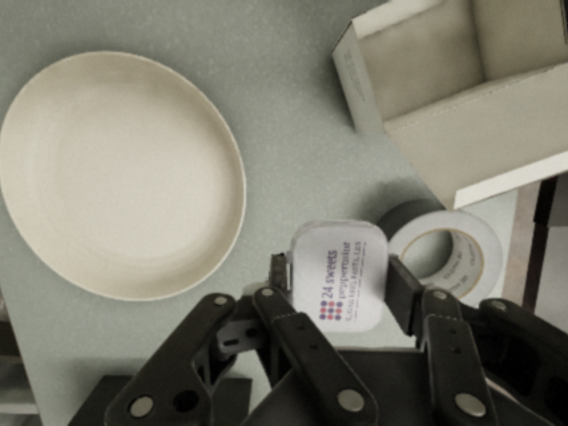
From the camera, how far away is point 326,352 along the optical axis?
8.3 centimetres

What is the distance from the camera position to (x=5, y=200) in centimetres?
29.7

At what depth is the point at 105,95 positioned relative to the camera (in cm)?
29.9

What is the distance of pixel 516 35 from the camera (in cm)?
25.5

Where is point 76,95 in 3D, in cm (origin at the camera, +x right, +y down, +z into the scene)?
(-20.9, -11.8, 29.6)

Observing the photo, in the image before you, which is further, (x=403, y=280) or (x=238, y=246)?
(x=238, y=246)

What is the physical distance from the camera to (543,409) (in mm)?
99

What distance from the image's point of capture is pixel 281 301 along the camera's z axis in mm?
114

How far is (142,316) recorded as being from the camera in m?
0.374

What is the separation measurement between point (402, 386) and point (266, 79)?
0.950 feet

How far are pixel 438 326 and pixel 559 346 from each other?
0.035 metres

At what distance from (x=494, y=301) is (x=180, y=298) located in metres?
0.332

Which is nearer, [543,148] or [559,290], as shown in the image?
[543,148]

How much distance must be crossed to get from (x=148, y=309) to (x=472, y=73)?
0.439 m

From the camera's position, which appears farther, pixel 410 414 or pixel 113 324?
pixel 113 324

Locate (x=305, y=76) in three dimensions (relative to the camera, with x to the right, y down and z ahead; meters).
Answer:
(0.021, -0.135, 0.304)

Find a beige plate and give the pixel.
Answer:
(75, 175)

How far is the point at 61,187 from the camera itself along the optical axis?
0.323 metres

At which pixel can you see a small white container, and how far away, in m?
(327, 292), 0.158 m
